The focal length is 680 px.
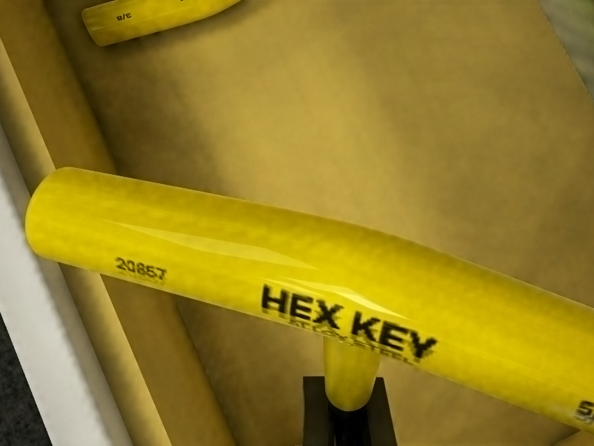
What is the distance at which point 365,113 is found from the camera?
0.359 metres

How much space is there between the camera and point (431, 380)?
33.7 cm

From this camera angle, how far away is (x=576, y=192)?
34.4 centimetres

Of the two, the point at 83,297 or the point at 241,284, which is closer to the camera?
the point at 241,284

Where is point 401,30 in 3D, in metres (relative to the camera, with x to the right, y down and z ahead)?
(0.056, -0.103, 0.364)

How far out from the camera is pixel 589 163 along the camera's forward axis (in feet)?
1.135

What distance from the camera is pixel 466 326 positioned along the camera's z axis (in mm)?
102

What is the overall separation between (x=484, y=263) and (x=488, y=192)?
3.6cm

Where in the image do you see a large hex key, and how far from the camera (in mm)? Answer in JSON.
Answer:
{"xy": [431, 320], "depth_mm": 103}

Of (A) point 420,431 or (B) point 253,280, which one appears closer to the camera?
(B) point 253,280

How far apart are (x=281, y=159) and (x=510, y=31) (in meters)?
0.140

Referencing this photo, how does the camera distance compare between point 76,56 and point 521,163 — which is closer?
point 521,163

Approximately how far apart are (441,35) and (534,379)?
29.1cm

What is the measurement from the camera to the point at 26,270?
24.1 cm

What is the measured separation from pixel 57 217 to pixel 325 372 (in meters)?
0.060

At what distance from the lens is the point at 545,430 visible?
32.9 cm

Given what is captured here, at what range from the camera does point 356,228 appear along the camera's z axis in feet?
0.365

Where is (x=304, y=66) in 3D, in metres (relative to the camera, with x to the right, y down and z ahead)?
(0.004, -0.084, 0.366)
